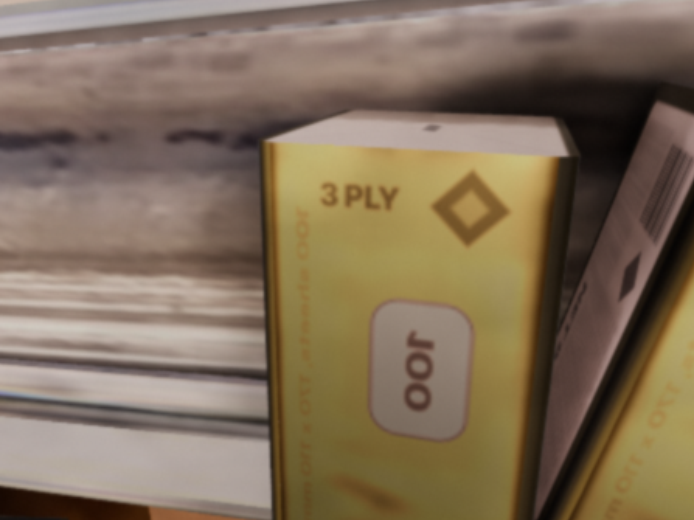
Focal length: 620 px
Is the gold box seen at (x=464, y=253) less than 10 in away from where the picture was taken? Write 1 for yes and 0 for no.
1
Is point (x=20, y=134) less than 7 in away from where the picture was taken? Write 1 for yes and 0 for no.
0
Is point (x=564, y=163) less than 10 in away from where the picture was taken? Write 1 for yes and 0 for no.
1
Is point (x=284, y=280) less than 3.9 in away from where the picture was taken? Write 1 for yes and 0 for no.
0
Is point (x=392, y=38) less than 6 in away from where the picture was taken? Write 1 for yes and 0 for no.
0
